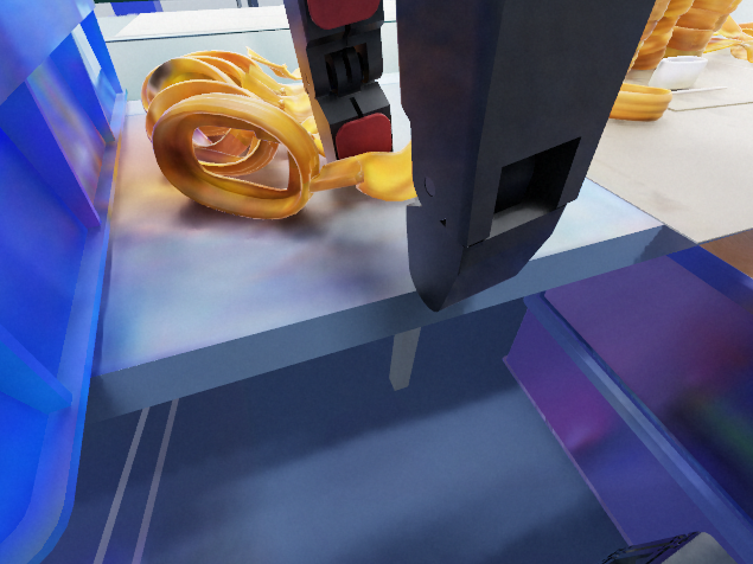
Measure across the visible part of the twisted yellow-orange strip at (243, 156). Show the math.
Real span ≈ 15.1 cm
Opposite edges: (151, 133), (411, 198)
Apparent span = √((411 - 151)² + (198 - 133)²) = 268 px
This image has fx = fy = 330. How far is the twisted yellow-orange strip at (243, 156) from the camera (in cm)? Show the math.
Distance = focal length × real span / apparent span = 330 × 15.1 / 268 = 18.6 cm
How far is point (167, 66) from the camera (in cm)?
24.7
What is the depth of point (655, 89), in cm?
29.6
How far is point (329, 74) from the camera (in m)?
0.177
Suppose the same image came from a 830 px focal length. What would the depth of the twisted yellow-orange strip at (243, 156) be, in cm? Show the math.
Distance = focal length × real span / apparent span = 830 × 15.1 / 268 = 46.8 cm
